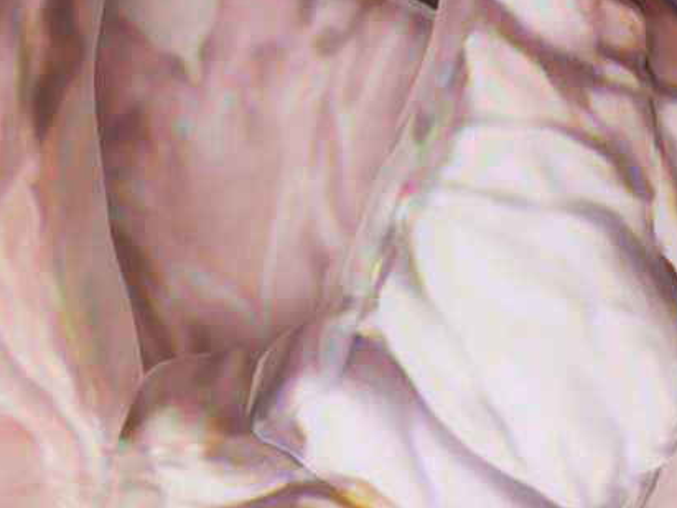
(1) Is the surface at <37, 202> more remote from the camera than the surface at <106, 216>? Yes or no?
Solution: No
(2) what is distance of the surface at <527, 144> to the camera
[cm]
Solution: 11.7
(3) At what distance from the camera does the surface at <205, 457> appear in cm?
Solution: 13.1
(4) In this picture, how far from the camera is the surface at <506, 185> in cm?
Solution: 12.1
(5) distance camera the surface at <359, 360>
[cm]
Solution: 13.6
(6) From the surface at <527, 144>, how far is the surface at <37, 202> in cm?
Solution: 8.9
